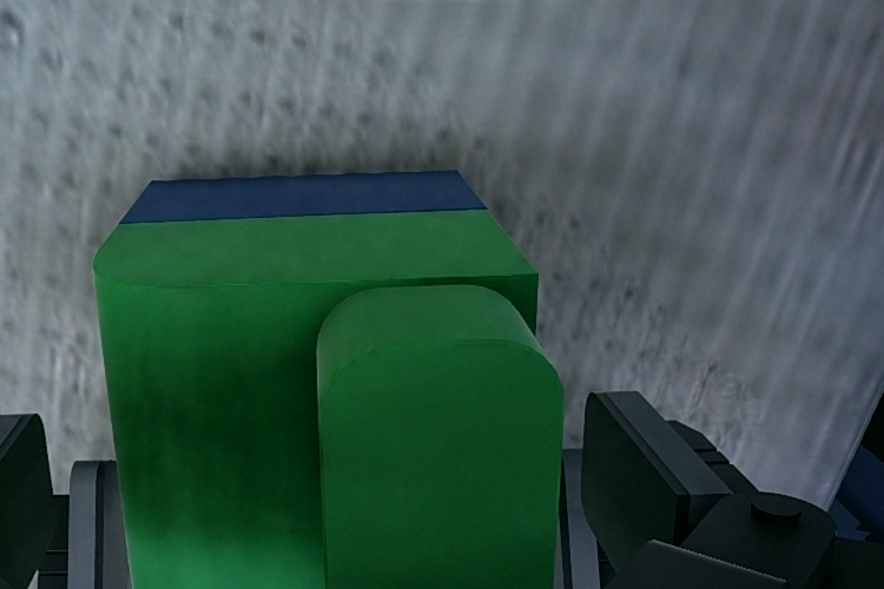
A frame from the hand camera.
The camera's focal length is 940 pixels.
Q1. Would moving the gripper 2.7 cm in its pointing direction leave it still before the surface at <698, 164>?
A1. Yes.

Q2. If the gripper were to line up with the surface at <698, 164>, would it shift left or right?
A2. From what I can see, right.

